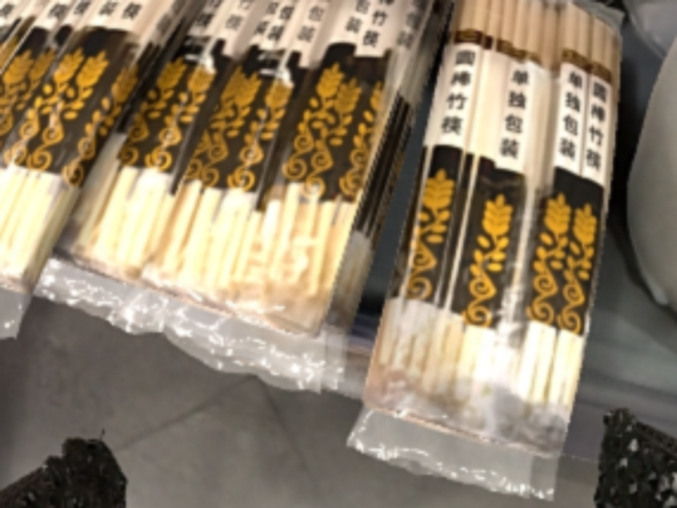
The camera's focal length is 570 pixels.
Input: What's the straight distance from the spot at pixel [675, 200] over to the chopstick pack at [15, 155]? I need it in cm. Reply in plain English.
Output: The distance separating the spot at pixel [675, 200] and the chopstick pack at [15, 155] is roughly 26.0 centimeters.
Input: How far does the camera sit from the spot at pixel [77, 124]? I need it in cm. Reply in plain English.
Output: The range from the camera to the spot at pixel [77, 124] is 19.6 centimeters.
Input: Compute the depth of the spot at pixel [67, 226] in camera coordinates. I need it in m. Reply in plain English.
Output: The depth of the spot at pixel [67, 226] is 0.201 meters.
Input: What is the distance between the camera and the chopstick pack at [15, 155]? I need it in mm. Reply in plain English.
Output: The chopstick pack at [15, 155] is at a depth of 190 millimeters.
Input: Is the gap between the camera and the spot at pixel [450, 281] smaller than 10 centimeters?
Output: No.
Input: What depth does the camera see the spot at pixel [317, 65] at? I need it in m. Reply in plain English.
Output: The distance between the lens and the spot at pixel [317, 65] is 0.227 meters.
